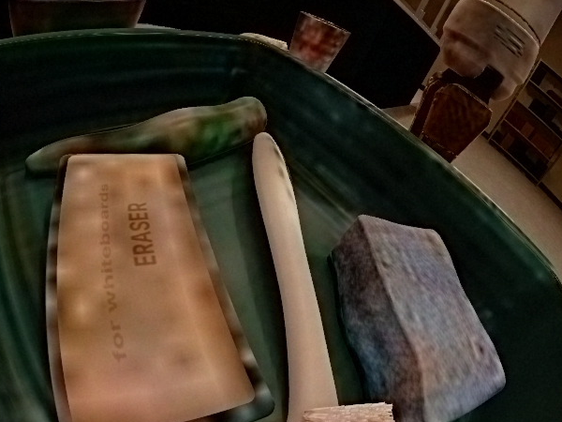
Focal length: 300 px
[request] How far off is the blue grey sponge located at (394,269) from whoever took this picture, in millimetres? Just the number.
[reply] 128
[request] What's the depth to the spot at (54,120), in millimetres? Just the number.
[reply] 147
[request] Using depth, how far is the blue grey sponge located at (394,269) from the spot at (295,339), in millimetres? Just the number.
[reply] 55
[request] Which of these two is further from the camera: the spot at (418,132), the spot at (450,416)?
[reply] spot at (418,132)
